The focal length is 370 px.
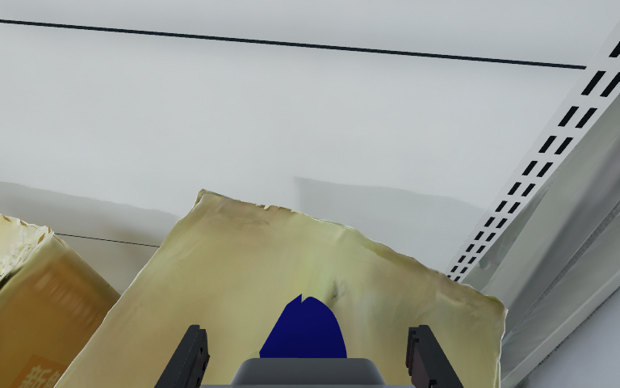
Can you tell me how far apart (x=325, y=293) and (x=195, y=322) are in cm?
6.8

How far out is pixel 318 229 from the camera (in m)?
0.219

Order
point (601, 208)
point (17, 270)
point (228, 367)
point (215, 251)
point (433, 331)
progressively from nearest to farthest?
1. point (228, 367)
2. point (433, 331)
3. point (215, 251)
4. point (17, 270)
5. point (601, 208)

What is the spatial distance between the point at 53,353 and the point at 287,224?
308 mm

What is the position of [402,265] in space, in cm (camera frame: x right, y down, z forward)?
(5.3, 4.1, 21.4)

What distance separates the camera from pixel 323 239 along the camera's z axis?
0.213 metres

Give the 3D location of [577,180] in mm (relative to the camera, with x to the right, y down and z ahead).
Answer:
(247, -12, 345)

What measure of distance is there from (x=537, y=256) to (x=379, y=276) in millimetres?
291

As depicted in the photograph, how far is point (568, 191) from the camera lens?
357 mm

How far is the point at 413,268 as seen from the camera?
0.215 m

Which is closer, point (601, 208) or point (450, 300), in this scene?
point (450, 300)

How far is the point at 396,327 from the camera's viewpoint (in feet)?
0.634

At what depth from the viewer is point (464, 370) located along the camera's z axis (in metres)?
0.191

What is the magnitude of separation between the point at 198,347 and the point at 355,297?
0.309 ft

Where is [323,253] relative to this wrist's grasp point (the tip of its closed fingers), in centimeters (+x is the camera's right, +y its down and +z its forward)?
(0.8, -2.2, 7.2)

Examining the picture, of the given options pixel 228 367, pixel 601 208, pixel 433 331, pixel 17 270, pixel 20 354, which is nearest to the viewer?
pixel 228 367

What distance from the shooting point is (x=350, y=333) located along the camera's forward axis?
18.6cm

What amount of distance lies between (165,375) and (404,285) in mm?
135

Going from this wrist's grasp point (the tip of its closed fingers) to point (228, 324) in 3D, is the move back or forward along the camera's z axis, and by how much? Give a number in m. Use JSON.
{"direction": "forward", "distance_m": 0.052}

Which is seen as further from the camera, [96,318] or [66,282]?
[96,318]

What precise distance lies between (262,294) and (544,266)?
360 mm

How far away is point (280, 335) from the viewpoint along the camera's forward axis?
0.131 m

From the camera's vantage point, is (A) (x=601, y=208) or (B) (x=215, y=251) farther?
(A) (x=601, y=208)

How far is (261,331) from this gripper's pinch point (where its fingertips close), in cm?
5.4

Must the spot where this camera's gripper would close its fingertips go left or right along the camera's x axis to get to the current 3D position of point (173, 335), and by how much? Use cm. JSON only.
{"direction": "left", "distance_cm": 6.8}

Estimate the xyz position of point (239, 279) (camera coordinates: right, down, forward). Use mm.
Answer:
(-39, 47, 205)

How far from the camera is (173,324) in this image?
192 mm
